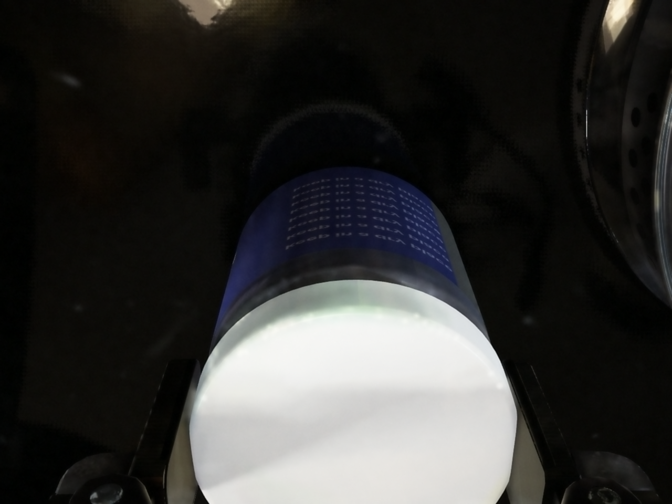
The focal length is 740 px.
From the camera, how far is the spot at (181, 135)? About 20.7 centimetres
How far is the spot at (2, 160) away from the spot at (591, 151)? About 16.8 centimetres
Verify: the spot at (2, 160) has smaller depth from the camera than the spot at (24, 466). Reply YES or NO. YES
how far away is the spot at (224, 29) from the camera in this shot About 19.6 centimetres
